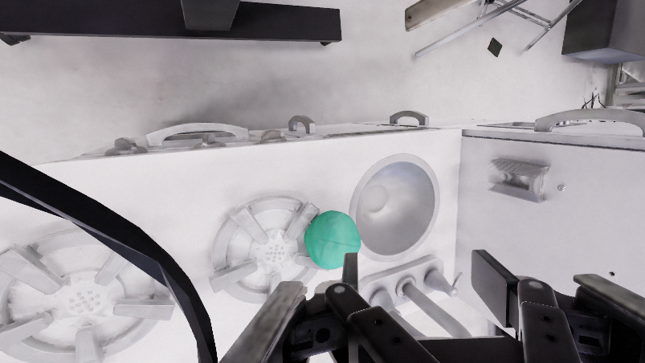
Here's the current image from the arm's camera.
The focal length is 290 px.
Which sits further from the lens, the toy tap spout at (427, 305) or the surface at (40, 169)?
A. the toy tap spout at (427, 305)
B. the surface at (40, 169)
A.
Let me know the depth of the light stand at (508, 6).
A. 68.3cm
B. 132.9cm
A.
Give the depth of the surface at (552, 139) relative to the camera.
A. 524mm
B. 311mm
B.
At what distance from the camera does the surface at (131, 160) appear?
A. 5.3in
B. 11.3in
B.
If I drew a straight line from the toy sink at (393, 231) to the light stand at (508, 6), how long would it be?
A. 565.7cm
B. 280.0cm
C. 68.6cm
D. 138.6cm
C.
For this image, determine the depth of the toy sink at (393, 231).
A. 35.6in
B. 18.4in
B.
